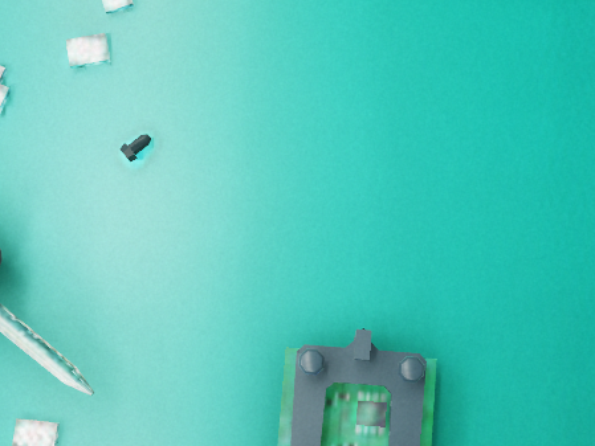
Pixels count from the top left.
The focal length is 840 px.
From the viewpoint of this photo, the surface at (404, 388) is 14.2 cm away.
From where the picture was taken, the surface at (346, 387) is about 14.5 cm away.
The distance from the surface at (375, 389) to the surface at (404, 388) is 0.6 cm.
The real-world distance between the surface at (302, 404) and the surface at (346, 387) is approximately 0.9 cm.
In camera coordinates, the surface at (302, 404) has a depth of 14.2 cm.
